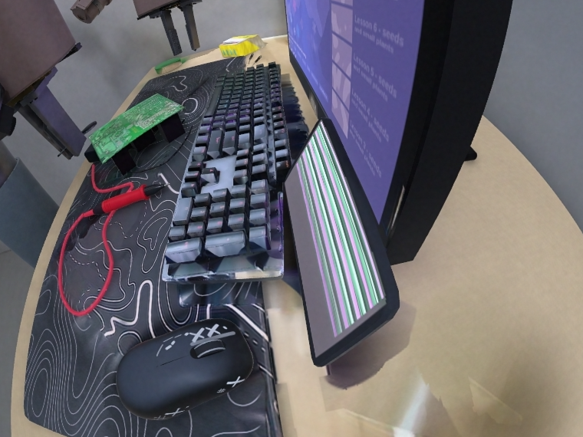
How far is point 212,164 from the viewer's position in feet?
0.960

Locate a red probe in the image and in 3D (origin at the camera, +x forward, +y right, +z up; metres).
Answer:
(136, 193), at (0.282, -0.188, 0.030)

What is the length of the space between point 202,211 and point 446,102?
208mm

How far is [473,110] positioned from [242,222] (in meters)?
0.179

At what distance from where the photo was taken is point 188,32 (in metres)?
0.354

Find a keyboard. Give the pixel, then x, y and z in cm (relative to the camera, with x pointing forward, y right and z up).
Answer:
(248, 231), at (22.6, -3.7, -1.1)

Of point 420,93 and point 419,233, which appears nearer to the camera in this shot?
point 420,93

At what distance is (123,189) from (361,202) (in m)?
0.321

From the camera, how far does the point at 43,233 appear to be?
0.416 m

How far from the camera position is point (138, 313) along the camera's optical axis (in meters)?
0.203

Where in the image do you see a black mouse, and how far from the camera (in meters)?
(159, 387), 0.131 meters

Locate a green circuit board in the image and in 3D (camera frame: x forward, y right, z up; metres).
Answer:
[149,110], at (0.355, -0.226, 0.171)

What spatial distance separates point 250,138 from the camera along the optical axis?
11.75 inches

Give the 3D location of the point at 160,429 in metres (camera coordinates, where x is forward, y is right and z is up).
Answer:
(0.139, -0.100, -0.161)

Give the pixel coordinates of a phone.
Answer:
[343, 235]

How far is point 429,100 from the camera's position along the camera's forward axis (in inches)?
3.14

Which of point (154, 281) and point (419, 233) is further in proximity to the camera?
point (154, 281)

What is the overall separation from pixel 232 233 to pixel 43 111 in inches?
8.43

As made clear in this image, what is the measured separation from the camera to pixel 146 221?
272 mm

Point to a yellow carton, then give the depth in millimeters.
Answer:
(230, 50), 617 millimeters

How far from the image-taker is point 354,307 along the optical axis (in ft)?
0.437

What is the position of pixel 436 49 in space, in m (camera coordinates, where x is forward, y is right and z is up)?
(0.065, 0.048, 0.056)
